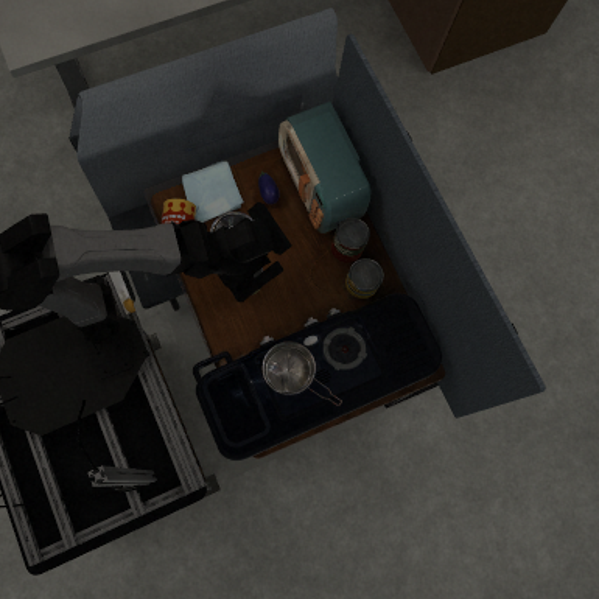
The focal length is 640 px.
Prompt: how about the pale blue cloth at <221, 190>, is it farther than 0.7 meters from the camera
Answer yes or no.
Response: Yes

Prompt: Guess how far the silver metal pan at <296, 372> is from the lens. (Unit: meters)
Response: 1.21 meters

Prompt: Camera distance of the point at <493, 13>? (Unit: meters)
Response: 2.07 meters

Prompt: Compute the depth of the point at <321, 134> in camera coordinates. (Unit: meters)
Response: 1.25 meters

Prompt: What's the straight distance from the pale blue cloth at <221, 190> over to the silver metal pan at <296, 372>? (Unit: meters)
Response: 0.42 meters

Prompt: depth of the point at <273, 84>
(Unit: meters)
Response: 1.36 meters

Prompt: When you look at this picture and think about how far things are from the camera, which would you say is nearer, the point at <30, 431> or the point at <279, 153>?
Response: The point at <30, 431>

